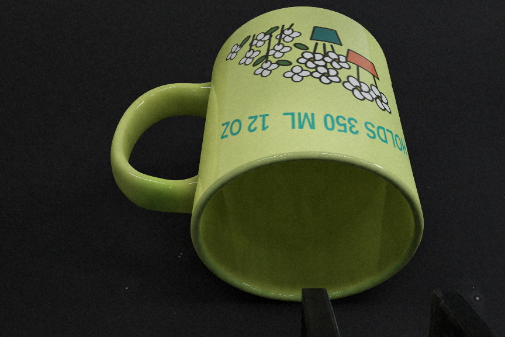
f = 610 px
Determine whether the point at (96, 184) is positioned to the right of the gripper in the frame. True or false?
False.
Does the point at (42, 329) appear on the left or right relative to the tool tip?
Left.
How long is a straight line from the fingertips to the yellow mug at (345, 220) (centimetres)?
10.9 cm.
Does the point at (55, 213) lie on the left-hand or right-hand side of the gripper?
Left.
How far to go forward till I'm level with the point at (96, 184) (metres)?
0.142 m.
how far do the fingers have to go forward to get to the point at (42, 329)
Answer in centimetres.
7.5 cm.
